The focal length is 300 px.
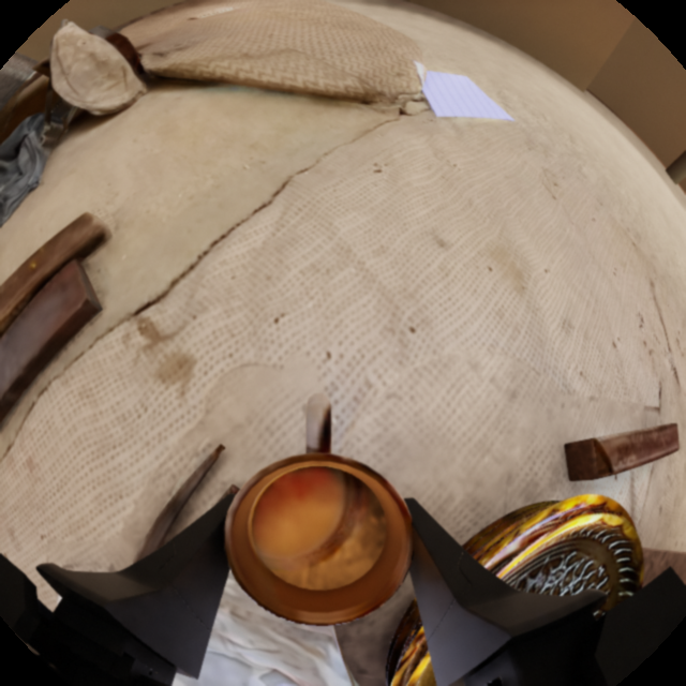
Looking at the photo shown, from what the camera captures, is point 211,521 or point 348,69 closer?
point 211,521

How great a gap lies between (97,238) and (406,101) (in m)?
0.457

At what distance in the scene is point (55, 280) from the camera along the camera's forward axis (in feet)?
0.569

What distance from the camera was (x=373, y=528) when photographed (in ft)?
0.350

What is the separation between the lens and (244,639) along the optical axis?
9.9 centimetres

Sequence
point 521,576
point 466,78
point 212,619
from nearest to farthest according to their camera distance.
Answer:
point 212,619
point 521,576
point 466,78

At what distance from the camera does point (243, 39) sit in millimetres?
330

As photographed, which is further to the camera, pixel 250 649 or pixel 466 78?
pixel 466 78

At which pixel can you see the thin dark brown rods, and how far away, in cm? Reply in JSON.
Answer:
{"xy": [161, 533], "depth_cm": 13.8}

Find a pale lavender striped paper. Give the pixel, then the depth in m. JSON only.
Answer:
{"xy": [444, 88], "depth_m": 0.387}

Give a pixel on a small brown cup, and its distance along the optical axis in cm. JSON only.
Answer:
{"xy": [309, 524], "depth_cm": 10.6}

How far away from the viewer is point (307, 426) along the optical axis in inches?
3.92

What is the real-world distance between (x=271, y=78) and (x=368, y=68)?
0.615 ft

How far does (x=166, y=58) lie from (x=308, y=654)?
69.6 centimetres

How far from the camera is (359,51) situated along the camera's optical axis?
352 mm

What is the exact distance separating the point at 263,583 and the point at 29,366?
0.245m

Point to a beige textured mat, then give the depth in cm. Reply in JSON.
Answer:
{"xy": [348, 66], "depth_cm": 32.4}

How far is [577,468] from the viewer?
17.2 cm

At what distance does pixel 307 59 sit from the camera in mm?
293

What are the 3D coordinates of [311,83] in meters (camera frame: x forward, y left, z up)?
(0.285, 0.040, 0.333)

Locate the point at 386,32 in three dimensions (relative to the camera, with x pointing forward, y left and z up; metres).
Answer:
(0.430, -0.101, 0.721)
